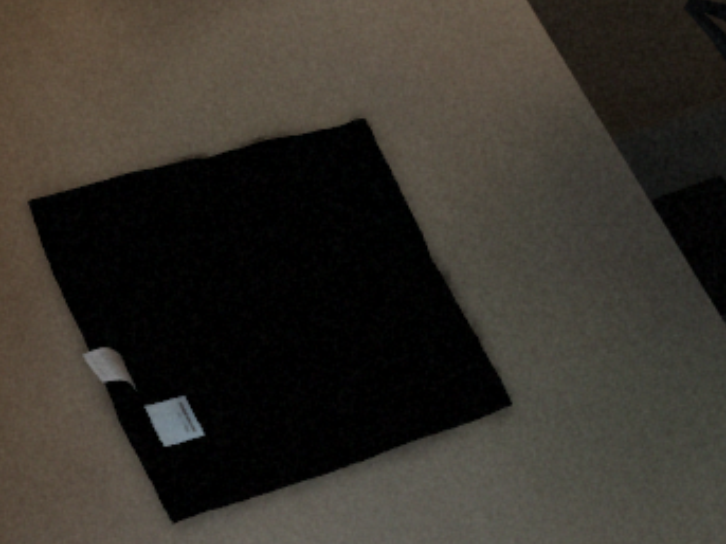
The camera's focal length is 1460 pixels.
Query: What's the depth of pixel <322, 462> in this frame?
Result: about 1.18m
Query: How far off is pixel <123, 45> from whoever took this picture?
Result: about 1.35m
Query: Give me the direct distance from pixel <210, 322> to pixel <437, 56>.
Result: about 0.38m
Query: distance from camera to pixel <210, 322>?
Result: about 1.22m
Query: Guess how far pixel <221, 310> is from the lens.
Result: about 1.23m
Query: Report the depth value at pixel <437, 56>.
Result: about 1.43m
